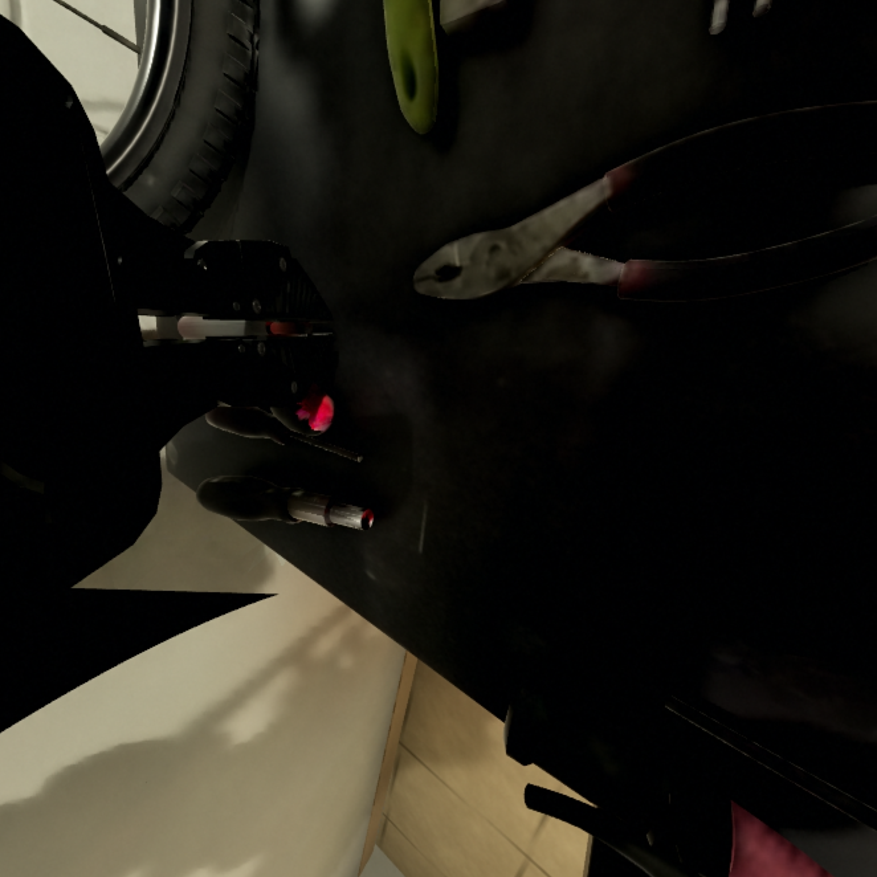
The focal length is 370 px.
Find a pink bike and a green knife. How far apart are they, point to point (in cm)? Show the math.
Pink bike: at (596, 766), depth ≈ 15.5 cm
Green knife: at (413, 16), depth ≈ 14.3 cm
Offset in the image plane ≈ 31.3 cm
Depth offset = 15.5 - 14.3 = 1.2 cm
Total distance = √(offset in the image plane² + depth offset²) = √(31.3² + 1.2²) = 31.3 cm
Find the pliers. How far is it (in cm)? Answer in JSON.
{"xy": [716, 154], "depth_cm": 11.0}
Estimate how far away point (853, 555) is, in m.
0.122
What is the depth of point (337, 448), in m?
0.222
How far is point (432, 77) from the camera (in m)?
0.150
